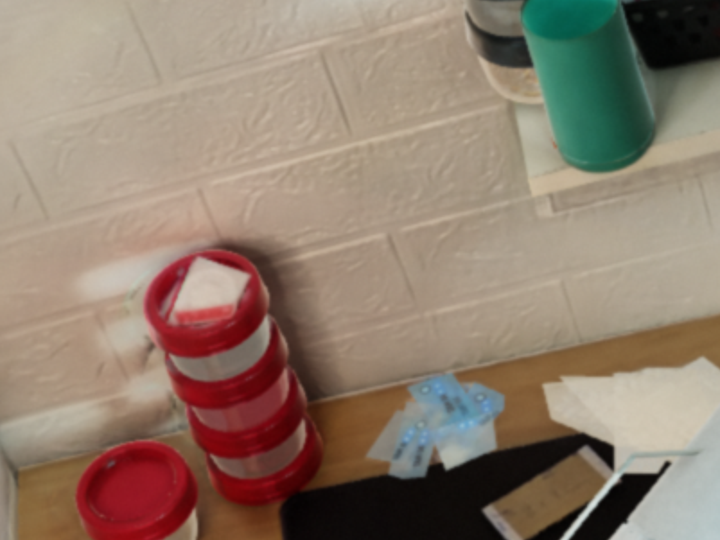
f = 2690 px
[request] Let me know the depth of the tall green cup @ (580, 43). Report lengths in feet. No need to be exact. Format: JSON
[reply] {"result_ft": 4}
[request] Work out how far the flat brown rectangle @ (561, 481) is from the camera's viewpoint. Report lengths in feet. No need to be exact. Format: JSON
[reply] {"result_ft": 6}
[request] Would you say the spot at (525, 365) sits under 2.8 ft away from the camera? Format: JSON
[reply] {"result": false}
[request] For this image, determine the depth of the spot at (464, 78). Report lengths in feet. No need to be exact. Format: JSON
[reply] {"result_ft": 5}
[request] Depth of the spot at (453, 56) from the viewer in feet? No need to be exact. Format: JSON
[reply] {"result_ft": 5}
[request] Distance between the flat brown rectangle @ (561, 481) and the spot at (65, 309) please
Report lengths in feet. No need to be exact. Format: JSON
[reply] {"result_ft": 1}
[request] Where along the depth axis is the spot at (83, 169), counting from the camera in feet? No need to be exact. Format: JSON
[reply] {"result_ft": 5}
